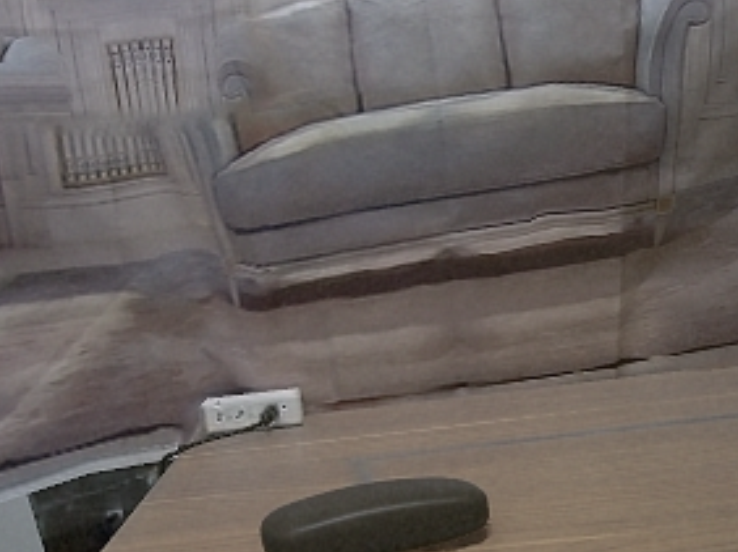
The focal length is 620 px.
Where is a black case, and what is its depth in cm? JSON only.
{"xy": [461, 508], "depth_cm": 41.6}
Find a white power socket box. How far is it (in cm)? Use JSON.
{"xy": [210, 422], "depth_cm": 85.4}
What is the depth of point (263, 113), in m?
0.829
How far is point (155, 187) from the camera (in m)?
0.858
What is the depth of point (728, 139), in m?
0.835
